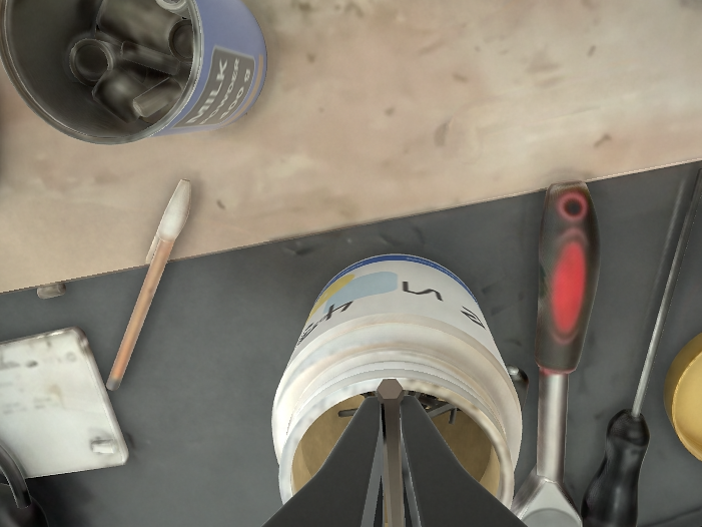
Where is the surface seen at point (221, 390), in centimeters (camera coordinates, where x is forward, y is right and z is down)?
(36.9, -8.2, 8.1)

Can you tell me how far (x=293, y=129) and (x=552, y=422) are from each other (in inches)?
8.79

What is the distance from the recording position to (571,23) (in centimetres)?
29.2

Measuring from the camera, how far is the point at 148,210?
0.33m

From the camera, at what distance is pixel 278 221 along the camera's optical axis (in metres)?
0.33

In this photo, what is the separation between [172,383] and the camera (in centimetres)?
37.1

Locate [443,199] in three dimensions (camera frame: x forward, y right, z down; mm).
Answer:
(319, 51, -35)

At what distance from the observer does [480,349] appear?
22.6cm

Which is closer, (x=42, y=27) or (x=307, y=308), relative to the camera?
(x=42, y=27)

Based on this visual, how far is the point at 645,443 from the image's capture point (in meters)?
0.33

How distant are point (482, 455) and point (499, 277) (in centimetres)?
10.7

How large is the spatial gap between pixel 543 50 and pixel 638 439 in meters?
0.22

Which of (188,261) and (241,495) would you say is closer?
(188,261)

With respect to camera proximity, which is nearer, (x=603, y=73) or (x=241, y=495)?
(x=603, y=73)

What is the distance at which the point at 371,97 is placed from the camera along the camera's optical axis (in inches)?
12.14

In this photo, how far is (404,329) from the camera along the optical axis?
0.732 ft

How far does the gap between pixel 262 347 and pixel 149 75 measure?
0.17 metres

